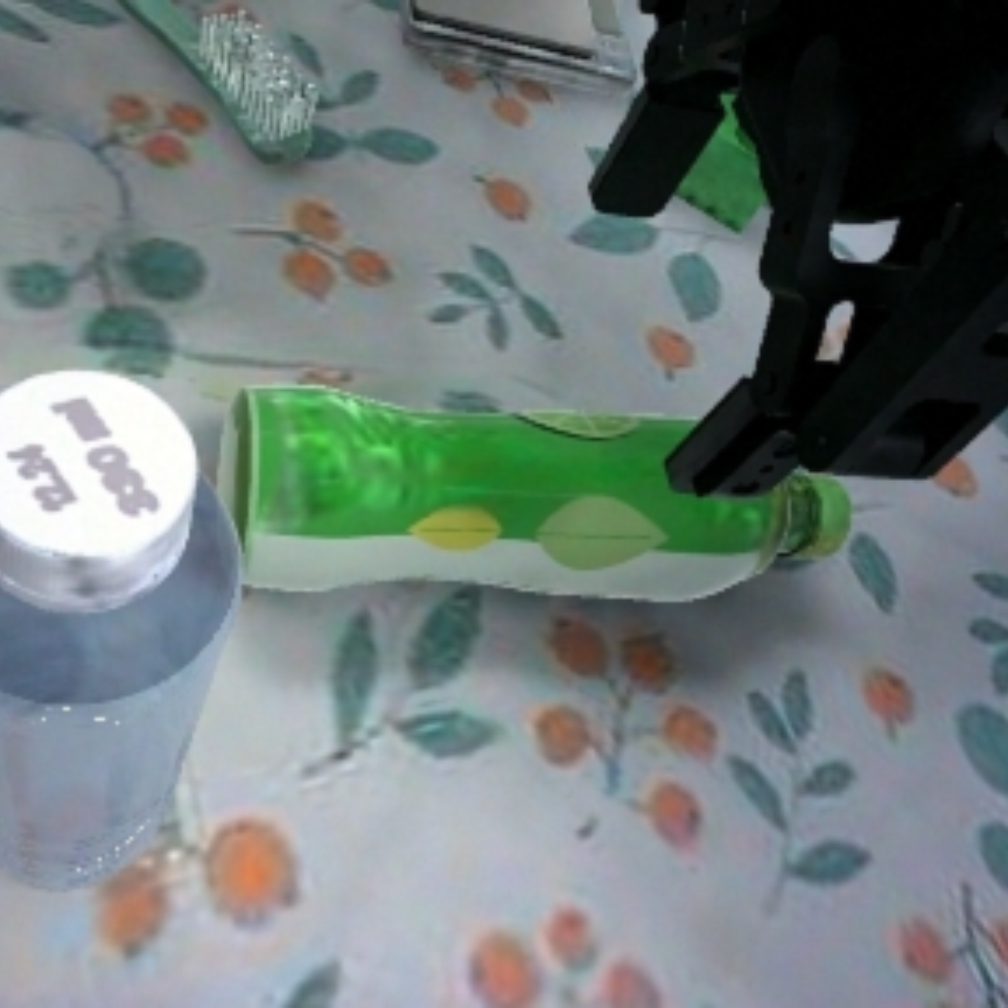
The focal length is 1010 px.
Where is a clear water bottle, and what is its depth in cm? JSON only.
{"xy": [75, 747], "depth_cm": 16.1}
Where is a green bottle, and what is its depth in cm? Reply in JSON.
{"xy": [334, 505], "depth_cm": 28.2}
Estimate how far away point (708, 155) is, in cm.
46.5
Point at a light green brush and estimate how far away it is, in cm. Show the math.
Position in the image: (218, 64)
Edges: (203, 84), (258, 34)
Span in the image = √((258 - 203)² + (84 - 34)²) = 74 px
True span ≈ 3.1 cm
Distance from the camera = focal length · true span / span in the image = 1010 · 3.1 / 74 = 42.3 cm
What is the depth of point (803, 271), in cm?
18.8
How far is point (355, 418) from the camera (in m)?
0.293
